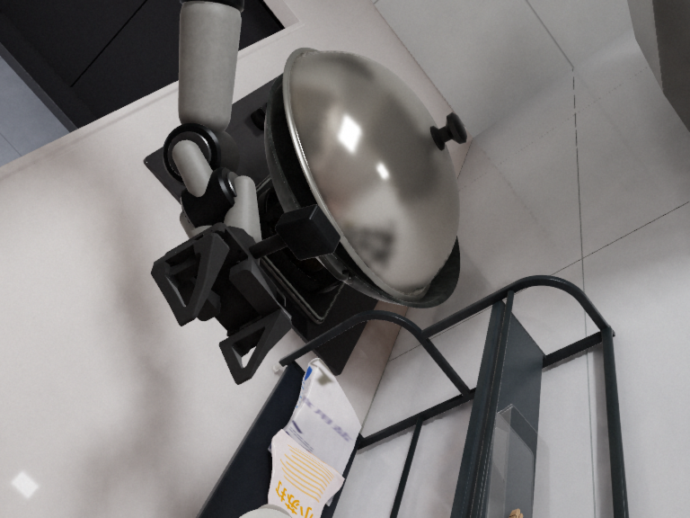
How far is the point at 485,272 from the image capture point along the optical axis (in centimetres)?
123.8

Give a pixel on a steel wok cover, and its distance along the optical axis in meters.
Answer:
[395, 139], 0.895 meters

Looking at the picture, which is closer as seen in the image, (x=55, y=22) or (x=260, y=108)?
(x=260, y=108)

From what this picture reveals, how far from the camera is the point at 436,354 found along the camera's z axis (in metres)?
0.872

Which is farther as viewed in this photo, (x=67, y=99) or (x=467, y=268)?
(x=67, y=99)

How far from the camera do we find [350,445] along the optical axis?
941 mm

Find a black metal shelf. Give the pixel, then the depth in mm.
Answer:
[503, 375], 706 mm

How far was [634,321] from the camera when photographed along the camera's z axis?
791mm

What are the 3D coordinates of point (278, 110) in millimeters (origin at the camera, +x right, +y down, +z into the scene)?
(-103, -229, 1040)

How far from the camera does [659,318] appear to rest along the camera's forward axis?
0.762 metres

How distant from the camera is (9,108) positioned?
6.383ft

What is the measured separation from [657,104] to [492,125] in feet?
3.172

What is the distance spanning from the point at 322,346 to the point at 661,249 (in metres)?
0.512

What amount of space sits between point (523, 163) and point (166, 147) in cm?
116.3

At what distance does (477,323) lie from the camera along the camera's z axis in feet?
3.558

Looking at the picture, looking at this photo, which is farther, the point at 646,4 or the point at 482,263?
the point at 482,263

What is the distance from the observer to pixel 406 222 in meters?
0.897

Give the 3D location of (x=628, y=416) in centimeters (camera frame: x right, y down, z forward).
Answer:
(27.9, 15.5, 66.7)

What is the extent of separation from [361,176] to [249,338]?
33.6 cm
